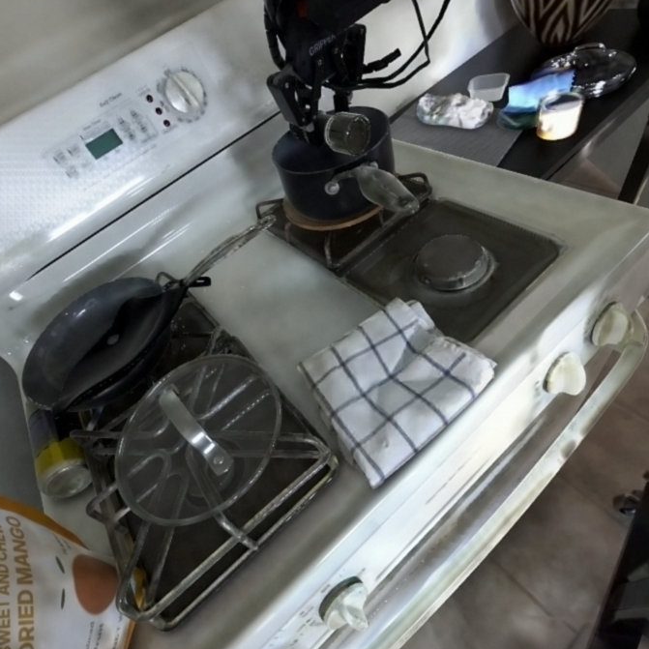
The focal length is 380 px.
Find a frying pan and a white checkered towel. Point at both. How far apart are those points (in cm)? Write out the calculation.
Frying pan: pixel (70, 349), depth ≈ 54.4 cm
White checkered towel: pixel (391, 363), depth ≈ 40.8 cm
Difference across the image ≈ 42.8 cm
Depth difference = 54.4 - 40.8 = 13.6 cm
Distance = sqrt(difference across the image^2 + depth difference^2) = sqrt(42.8^2 + 13.6^2) = 44.9 cm
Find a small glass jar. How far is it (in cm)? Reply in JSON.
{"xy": [340, 127], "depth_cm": 47.1}
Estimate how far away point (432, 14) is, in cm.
103.9
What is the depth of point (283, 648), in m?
0.35
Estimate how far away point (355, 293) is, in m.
0.53
